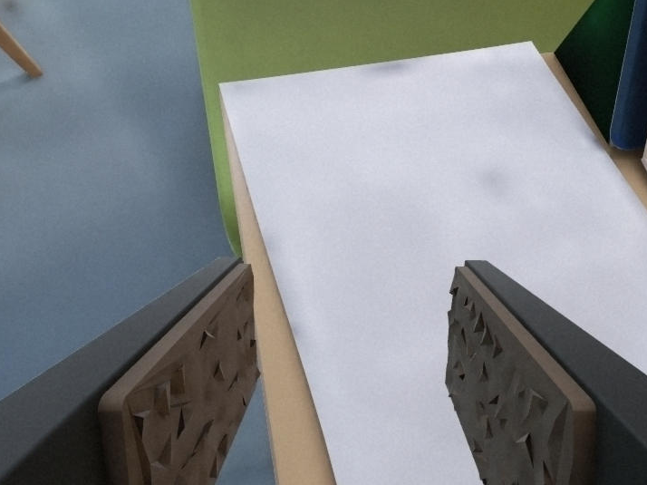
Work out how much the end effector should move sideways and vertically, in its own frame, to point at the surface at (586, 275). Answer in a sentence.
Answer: The alignment correction needed for the surface at (586, 275) in the end effector's frame is 12.0 cm right and 3.1 cm down.
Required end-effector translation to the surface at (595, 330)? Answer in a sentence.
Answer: You'd move 11.8 cm right, 5.4 cm down and 12.1 cm forward.
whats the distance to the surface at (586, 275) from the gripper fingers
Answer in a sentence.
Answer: I'd put it at 18.7 cm.
